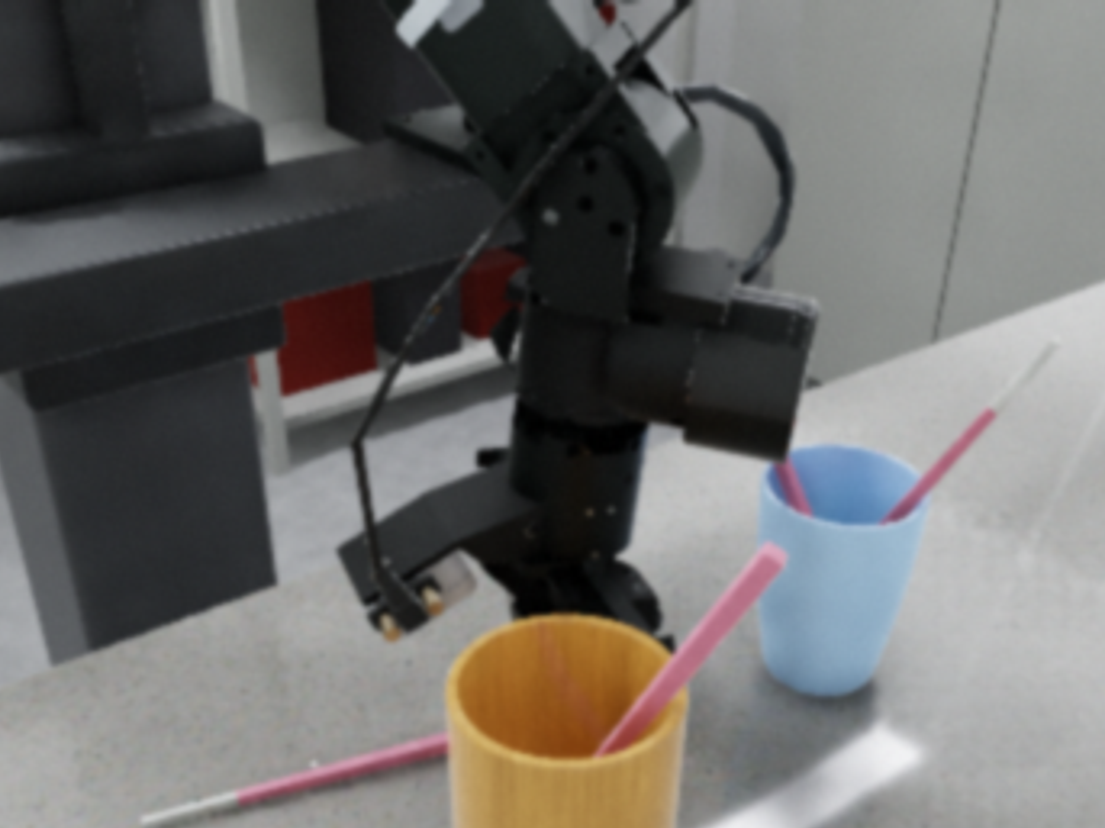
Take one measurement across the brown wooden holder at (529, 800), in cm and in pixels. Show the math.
Physical size: about 7.8 cm
Edges: (451, 816), (675, 816)
Size in pixels = 675 - 451 = 224 px
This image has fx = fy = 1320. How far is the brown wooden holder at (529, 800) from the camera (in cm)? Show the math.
Depth = focal length * physical size / size in pixels = 1320 * 7.8 / 224 = 46.0 cm
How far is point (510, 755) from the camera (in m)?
0.422
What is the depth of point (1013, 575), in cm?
75.0
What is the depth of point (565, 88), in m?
0.455
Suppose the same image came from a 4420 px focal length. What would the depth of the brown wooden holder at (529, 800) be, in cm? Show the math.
Depth = focal length * physical size / size in pixels = 4420 * 7.8 / 224 = 153.9 cm
